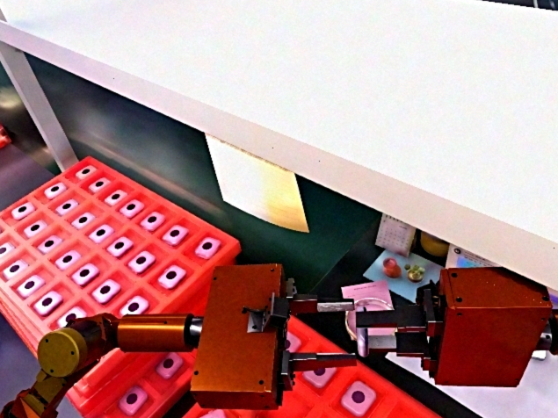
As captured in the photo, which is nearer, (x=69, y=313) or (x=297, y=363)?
(x=297, y=363)

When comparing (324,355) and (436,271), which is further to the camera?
(436,271)

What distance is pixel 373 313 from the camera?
485mm

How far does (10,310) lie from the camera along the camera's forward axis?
83.6 cm

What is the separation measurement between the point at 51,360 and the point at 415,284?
0.591 metres

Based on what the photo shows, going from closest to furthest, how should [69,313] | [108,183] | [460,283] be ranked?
[460,283]
[69,313]
[108,183]

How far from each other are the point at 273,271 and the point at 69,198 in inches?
26.03

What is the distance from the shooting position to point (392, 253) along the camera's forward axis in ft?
2.928

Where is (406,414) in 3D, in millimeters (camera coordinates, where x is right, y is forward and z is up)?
(175, 662, -284)

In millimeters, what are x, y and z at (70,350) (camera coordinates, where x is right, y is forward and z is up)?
(-209, 468, -143)

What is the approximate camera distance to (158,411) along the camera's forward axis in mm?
751

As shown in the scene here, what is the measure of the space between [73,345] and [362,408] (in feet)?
1.319

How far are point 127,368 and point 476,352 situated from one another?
20.89 inches

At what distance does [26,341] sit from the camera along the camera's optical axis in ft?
2.769

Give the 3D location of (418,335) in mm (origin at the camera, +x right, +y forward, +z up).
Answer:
(148, 514, -135)

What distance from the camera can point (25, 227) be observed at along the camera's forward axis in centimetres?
97.3

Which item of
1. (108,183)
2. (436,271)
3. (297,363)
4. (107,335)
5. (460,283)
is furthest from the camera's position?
(108,183)

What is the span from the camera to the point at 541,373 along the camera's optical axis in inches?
27.49

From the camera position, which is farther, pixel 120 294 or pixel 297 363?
pixel 120 294

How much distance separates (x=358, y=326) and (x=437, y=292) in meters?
0.082

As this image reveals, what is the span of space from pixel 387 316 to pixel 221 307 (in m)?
0.180

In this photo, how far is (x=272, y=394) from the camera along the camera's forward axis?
460 mm

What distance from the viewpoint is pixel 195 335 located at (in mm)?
518
